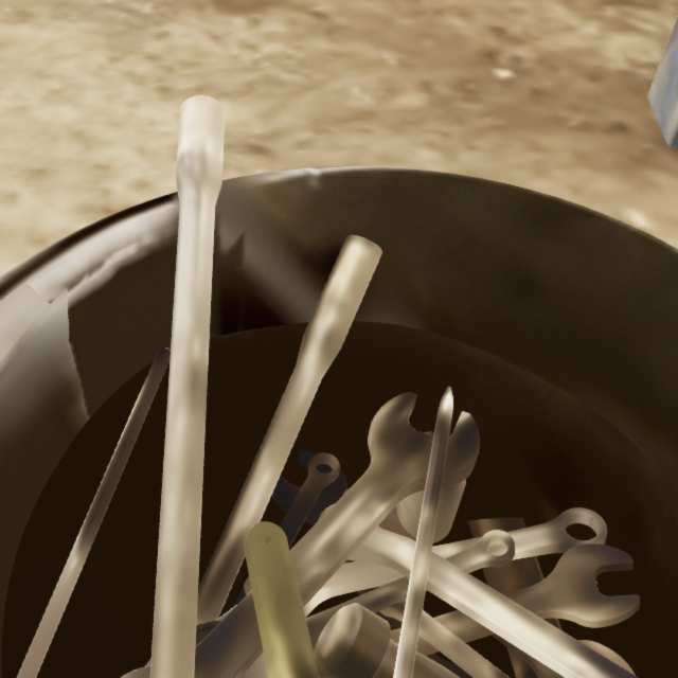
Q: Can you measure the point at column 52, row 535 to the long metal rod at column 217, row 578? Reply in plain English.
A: In the real scene, the point at column 52, row 535 and the long metal rod at column 217, row 578 are separated by 0.064 m, point to point.
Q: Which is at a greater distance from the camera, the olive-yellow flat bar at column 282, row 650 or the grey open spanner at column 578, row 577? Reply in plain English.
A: Of the two, the olive-yellow flat bar at column 282, row 650 and the grey open spanner at column 578, row 577, the farther is the grey open spanner.
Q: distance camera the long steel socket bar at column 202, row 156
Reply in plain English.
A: Looking through the camera, the long steel socket bar at column 202, row 156 is about 0.422 m away.
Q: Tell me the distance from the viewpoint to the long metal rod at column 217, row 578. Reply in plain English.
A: Looking through the camera, the long metal rod at column 217, row 578 is about 0.425 m away.
